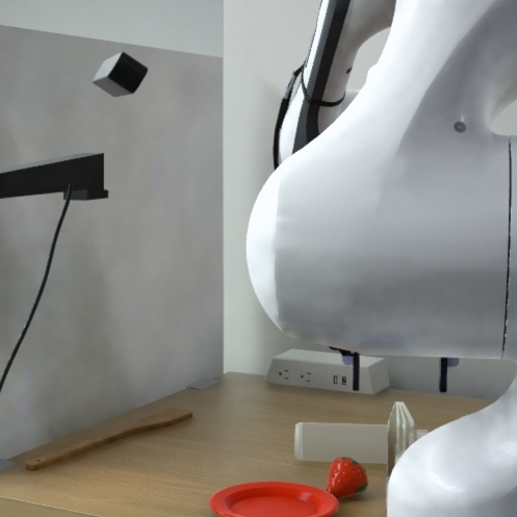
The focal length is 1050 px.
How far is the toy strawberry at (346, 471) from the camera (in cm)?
115.5
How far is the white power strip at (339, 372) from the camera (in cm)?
171.5
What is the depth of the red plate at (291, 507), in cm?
111.6
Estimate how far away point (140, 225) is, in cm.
158.4
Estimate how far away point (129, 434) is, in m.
1.45
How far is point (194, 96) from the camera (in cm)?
169.0
